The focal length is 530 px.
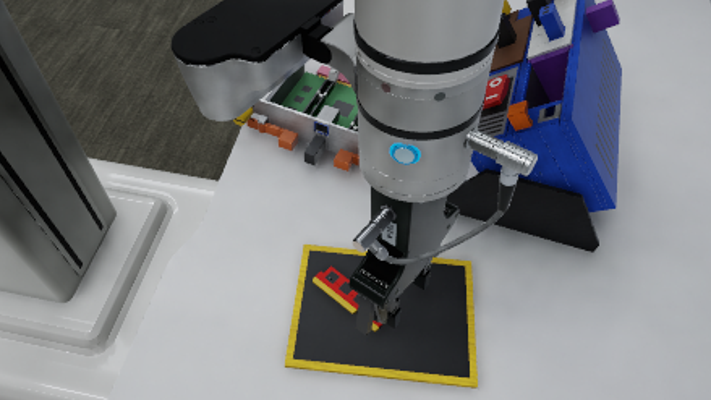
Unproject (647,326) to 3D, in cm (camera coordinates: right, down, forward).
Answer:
(25.3, 11.0, 46.9)

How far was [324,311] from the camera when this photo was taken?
1.485 feet

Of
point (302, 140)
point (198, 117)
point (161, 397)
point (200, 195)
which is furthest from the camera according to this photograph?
point (198, 117)

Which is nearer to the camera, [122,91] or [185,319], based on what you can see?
[185,319]

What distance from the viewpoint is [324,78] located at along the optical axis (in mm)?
623

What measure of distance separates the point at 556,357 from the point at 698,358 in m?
0.121

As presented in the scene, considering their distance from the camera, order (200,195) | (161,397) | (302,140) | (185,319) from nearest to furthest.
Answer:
(161,397) → (185,319) → (302,140) → (200,195)

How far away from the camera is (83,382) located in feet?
2.679

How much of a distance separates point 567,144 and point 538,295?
140 mm

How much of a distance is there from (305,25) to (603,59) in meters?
0.378

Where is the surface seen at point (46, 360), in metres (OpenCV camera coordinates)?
(-0.496, 0.257, 0.834)

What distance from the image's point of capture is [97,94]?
5.353ft

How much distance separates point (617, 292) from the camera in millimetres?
487

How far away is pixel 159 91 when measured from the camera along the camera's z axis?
165.5 centimetres

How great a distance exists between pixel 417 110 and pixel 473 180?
27.8 cm

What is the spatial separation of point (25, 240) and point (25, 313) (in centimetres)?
19.0

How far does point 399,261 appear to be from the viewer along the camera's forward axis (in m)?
0.278

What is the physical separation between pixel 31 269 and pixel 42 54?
1.256 meters

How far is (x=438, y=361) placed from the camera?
1.420ft

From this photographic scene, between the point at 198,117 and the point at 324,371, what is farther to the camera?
the point at 198,117

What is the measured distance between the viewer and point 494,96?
46.8 cm

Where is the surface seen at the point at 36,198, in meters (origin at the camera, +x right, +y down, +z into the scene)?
(-0.441, -0.002, 0.723)

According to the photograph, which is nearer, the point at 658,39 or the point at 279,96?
the point at 279,96
